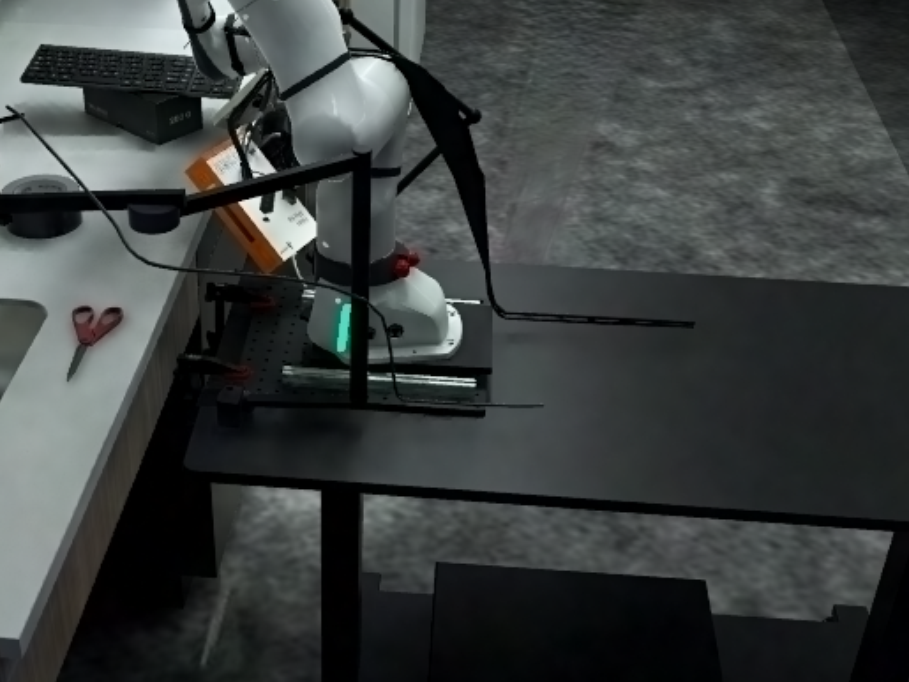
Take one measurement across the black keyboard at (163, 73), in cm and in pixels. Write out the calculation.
Real size ≈ 36.3 cm
Endpoints: (30, 63), (241, 80)
Apparent size = √((241 - 30)² + (80 - 63)²) = 212 px
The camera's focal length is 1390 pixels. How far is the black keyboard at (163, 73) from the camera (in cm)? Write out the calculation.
Distance from the camera = focal length × real size / apparent size = 1390 × 36.3 / 212 = 238.0 cm
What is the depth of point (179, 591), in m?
2.642
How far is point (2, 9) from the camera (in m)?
2.885
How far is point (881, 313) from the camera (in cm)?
217.1
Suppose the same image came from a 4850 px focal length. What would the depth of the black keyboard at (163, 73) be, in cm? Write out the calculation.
Distance from the camera = focal length × real size / apparent size = 4850 × 36.3 / 212 = 830.4 cm
